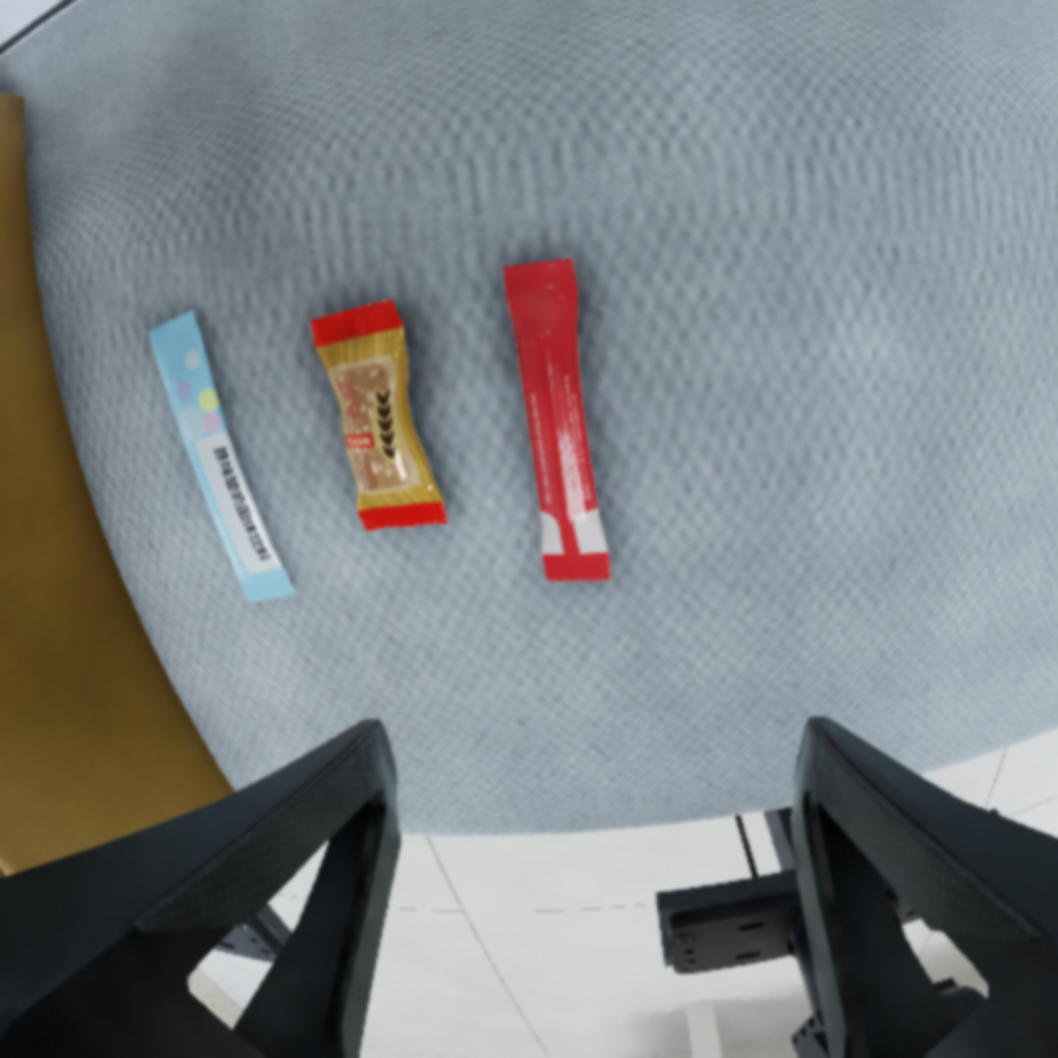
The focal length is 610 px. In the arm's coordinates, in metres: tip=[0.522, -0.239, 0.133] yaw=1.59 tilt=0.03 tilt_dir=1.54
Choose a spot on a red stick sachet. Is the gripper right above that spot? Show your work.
Red stick sachet: pixel (582, 535)
Spot straight below the gripper: (583, 522)
Gap right in the image ≈ 0.000 m
Gap up in the image ≈ -0.005 m
Image right, in the arm's axes = (cos(yaw), sin(yaw)) = (cos(1.59), sin(1.59)) = (-0.019, 1.000)
Image up, in the arm's axes = (-sin(yaw), cos(yaw)) = (-1.000, -0.019)
Move = gap right · image right + gap up · image up = 0.000 · (-0.019, 1.000) + (-0.005) · (-1.000, -0.019) = (0.005, 0.000) m
Goal = tip + move = (0.522, -0.239) + (0.005, 0.000) = (0.527, -0.239) m
Length of the move = √(0.005² + 0.000²) = 0.005 m
Lined up (within 0.02 m)? 0.005 < 0.02, so yes
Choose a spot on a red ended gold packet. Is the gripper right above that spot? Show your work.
Red ended gold packet: pixel (370, 387)
Spot straight below the gripper: (583, 522)
Gap right in the image ≈ -0.059 m
Gap up in the image ≈ 0.043 m
Image right, in the arm's axes = (cos(yaw), sin(yaw)) = (cos(1.59), sin(1.59)) = (-0.019, 1.000)
Image up, in the arm's axes = (-sin(yaw), cos(yaw)) = (-1.000, -0.019)
Move = gap right · image right + gap up · image up = -0.059 · (-0.019, 1.000) + 0.043 · (-1.000, -0.019) = (-0.042, -0.060) m
Goal = tip + move = (0.522, -0.239) + (-0.042, -0.060) = (0.480, -0.299) m
Length of the move = √((-0.042)² + (-0.060)²) = 0.073 m
Lined up (within 0.02 m)? 0.073 ≥ 0.02, so no
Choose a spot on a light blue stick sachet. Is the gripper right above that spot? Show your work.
Light blue stick sachet: pixel (237, 526)
Spot straight below the gripper: (583, 522)
Gap right in the image ≈ -0.119 m
Gap up in the image ≈ -0.003 m
Image right, in the arm's axes = (cos(yaw), sin(yaw)) = (cos(1.59), sin(1.59)) = (-0.019, 1.000)
Image up, in the arm's axes = (-sin(yaw), cos(yaw)) = (-1.000, -0.019)
Move = gap right · image right + gap up · image up = -0.119 · (-0.019, 1.000) + (-0.003) · (-1.000, -0.019) = (0.005, -0.119) m
Goal = tip + move = (0.522, -0.239) + (0.005, -0.119) = (0.527, -0.358) m
Length of the move = √(0.005² + (-0.119)²) = 0.119 m
Lined up (within 0.02 m)? 0.119 ≥ 0.02, so no
